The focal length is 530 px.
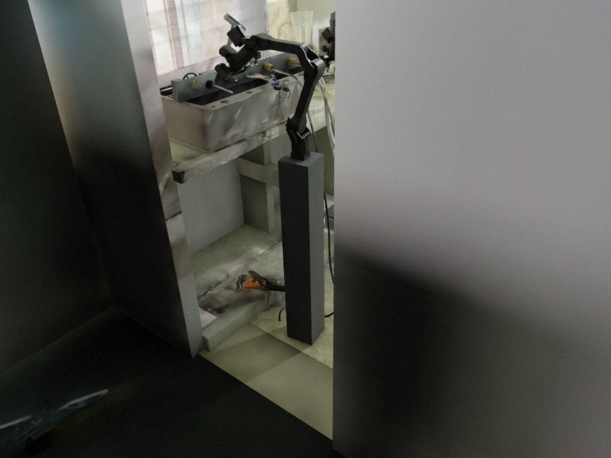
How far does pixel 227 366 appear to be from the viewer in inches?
99.14

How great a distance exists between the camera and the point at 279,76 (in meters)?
2.724

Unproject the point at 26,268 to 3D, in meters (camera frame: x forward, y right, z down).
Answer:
(2.449, -1.286, 0.183)

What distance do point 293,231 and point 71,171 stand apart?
108.4 centimetres

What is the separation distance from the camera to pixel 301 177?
215.7 cm

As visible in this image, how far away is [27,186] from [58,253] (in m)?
0.377

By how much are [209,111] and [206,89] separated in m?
0.152

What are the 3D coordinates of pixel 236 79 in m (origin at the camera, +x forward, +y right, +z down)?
(2.264, -0.294, -0.637)

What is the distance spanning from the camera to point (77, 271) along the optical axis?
8.759 ft

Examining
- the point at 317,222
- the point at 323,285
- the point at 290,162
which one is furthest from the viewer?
the point at 323,285

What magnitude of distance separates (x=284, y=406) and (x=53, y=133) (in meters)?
1.573

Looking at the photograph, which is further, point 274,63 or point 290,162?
point 274,63

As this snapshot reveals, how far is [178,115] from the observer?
224.8cm

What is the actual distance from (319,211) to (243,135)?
1.576 feet

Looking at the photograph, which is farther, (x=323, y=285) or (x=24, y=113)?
(x=323, y=285)

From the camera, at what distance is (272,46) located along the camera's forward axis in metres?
1.991

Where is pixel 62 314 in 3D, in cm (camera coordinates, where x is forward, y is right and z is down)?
(267.9, -122.6, 43.2)

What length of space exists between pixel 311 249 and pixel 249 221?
1.163m

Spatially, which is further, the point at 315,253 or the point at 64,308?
the point at 64,308

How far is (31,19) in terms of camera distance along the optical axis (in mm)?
2131

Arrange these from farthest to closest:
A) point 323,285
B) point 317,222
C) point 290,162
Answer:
point 323,285
point 317,222
point 290,162

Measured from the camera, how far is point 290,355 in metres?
2.569

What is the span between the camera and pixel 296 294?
8.198 feet
